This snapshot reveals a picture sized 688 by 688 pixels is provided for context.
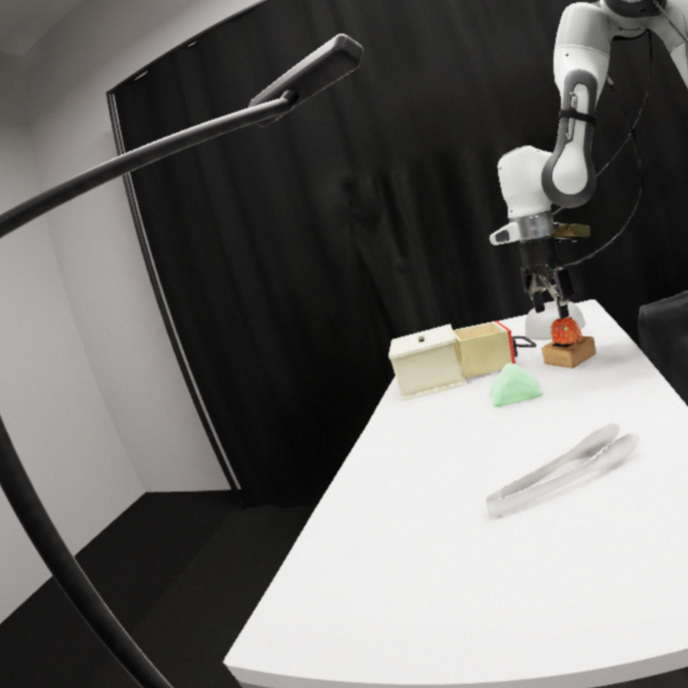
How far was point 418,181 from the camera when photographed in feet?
5.14

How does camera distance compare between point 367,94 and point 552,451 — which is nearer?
point 552,451

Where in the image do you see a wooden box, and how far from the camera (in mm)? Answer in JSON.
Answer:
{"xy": [416, 356], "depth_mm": 1008}

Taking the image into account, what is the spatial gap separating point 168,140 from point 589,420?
2.279ft

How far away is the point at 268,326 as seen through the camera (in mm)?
1941

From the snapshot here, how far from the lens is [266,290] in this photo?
1.89 metres

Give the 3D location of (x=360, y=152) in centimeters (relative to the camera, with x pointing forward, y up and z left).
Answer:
(158.8, 68.8, -5.0)

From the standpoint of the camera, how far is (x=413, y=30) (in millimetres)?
1398

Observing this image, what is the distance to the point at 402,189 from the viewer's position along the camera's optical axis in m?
1.57

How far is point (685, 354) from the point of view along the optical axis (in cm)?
63.5

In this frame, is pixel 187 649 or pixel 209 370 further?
pixel 209 370

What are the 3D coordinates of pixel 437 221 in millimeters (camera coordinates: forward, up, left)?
(1596, 434, -330)

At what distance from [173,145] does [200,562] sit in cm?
200.3

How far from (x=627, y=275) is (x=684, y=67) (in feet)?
3.21

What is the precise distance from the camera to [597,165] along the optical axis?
1354 millimetres

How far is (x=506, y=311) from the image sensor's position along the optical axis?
1.62 m

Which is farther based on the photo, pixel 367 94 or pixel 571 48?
pixel 367 94

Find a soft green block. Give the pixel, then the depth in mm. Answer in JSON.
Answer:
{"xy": [511, 389], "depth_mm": 824}

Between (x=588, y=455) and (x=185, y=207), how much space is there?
71.30 inches
